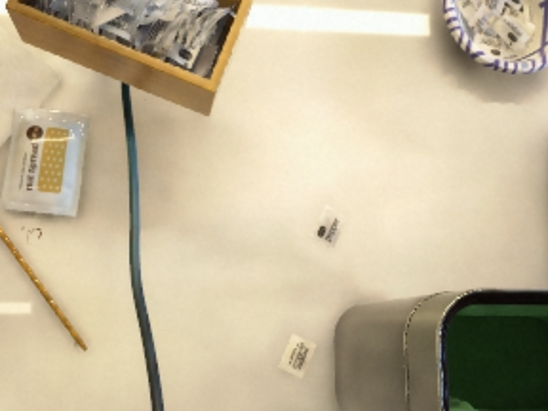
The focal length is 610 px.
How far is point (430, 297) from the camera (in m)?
0.448
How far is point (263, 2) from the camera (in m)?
0.656
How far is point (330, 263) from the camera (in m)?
0.620
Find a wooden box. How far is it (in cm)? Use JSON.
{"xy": [160, 73], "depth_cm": 48.0}
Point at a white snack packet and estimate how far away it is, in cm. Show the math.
Pixel: (35, 177)
Opposite edges: (37, 213), (52, 110)
Span in pixels = sqrt((52 - 37)^2 + (213 - 110)^2) = 104 px
Real span: about 10.6 cm
Depth = focal length * real span / span in pixels = 610 * 10.6 / 104 = 62.2 cm
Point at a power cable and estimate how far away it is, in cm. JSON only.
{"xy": [151, 352], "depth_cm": 42.1}
